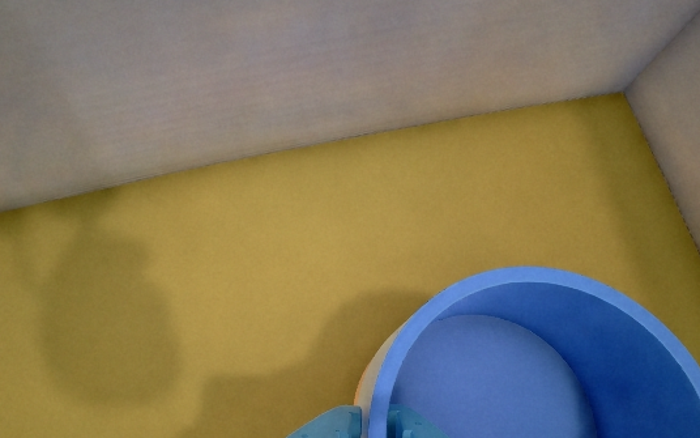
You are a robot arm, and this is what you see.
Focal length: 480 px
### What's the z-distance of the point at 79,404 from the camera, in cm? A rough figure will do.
It's 22 centimeters away.

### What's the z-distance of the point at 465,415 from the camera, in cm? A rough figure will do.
It's 16 centimeters away.

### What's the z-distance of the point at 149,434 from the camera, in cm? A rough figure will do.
It's 22 centimeters away.

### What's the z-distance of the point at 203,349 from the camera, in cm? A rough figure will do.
It's 23 centimeters away.

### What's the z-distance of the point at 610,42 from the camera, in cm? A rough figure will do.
It's 24 centimeters away.

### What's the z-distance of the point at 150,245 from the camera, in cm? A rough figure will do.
It's 25 centimeters away.

